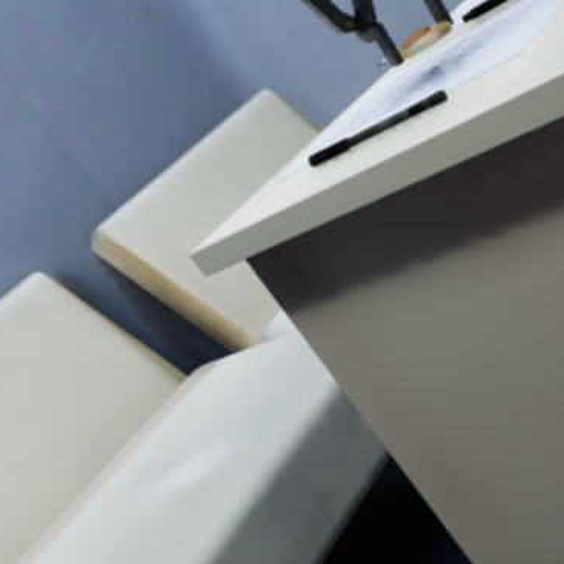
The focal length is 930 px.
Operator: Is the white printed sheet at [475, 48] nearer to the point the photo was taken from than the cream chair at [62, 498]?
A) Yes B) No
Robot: A
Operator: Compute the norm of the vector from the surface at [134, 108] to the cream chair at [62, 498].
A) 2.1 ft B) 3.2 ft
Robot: B
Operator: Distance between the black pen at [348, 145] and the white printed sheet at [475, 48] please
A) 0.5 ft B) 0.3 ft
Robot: A
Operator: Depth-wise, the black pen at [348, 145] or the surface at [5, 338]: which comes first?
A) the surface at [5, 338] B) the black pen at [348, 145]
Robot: B
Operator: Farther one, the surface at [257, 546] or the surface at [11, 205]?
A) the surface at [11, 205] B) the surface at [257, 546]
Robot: A
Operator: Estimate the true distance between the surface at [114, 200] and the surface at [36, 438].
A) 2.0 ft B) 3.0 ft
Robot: A
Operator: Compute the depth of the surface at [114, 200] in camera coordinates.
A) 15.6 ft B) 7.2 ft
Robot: B
